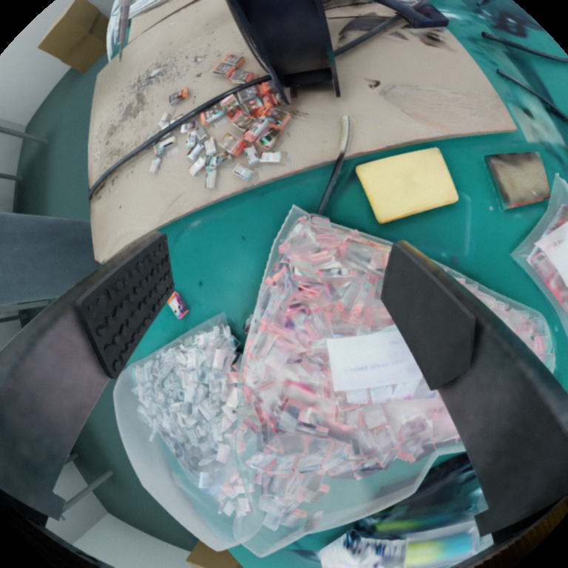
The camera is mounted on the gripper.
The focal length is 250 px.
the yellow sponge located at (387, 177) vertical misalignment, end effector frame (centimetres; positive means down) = -3.1
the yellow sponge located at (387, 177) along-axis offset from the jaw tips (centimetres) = 7.3
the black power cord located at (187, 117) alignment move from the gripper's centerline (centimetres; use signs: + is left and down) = (7.7, -8.1)
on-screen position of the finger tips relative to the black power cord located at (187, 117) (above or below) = below
